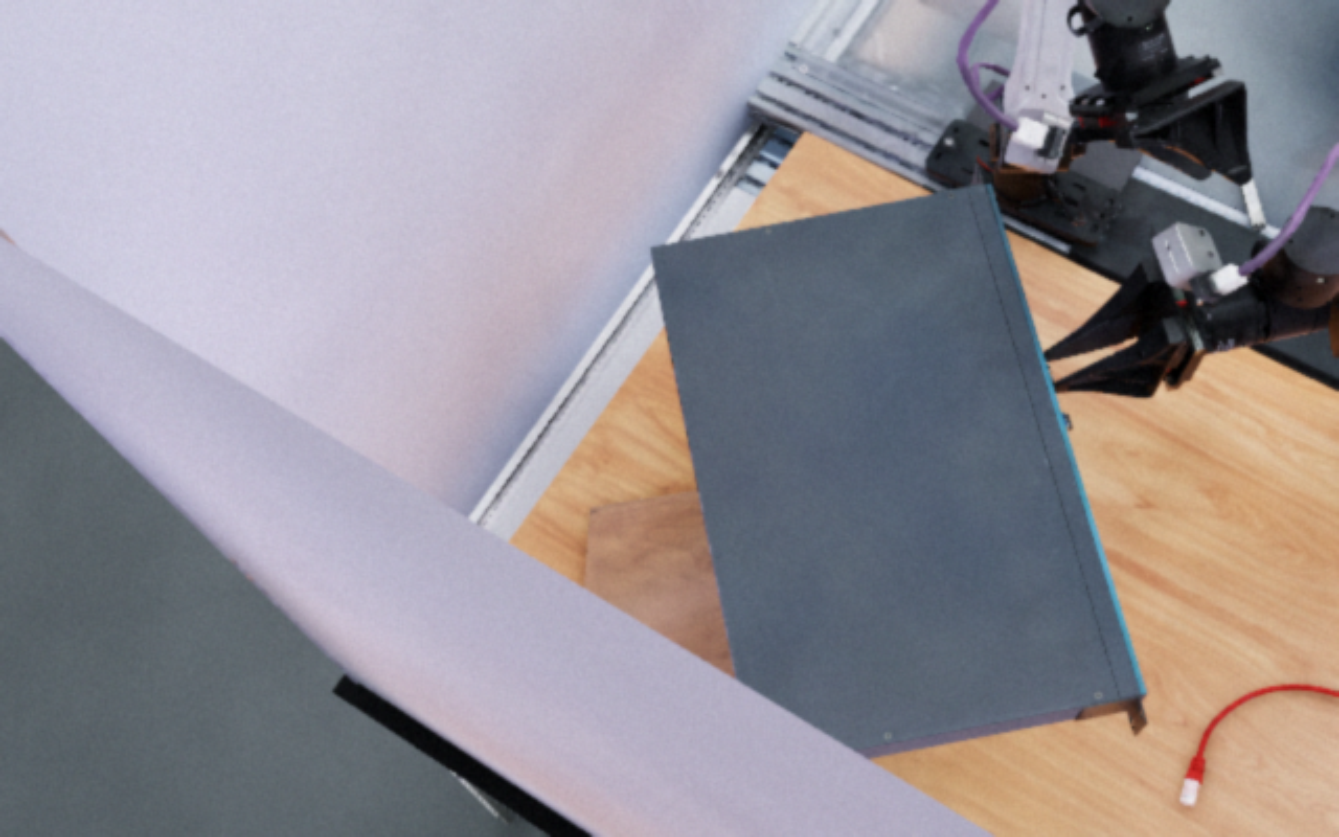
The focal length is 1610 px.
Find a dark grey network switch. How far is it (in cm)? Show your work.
Location: (798, 348)
Opposite edges: (762, 226), (894, 753)
Size in the image = √((894 − 762)² + (753 − 226)²) = 543 px
Real size ≈ 44.4 cm
Distance = focal length × real size ÷ size in the image = 1610 × 44.4 ÷ 543 = 131.6 cm
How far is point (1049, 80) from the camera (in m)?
1.49
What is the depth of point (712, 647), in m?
1.51
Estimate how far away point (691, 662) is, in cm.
58.1
